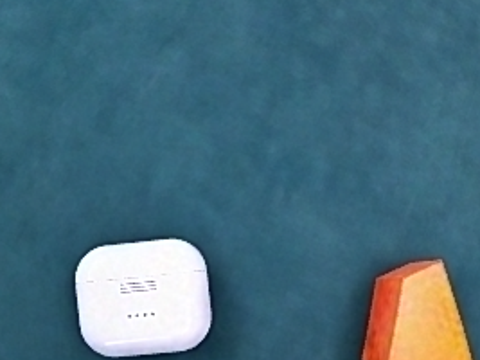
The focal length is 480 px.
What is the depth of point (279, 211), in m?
0.21
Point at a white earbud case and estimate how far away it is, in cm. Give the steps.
Location: (150, 296)
Opposite edges: (77, 304), (208, 291)
Apparent size = √((208 - 77)² + (304 - 291)²) = 132 px
True size ≈ 5.2 cm
Distance from the camera = focal length · true size / apparent size = 480 · 5.2 / 132 = 18.9 cm
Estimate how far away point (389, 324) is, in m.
0.18
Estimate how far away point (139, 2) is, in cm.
21.8
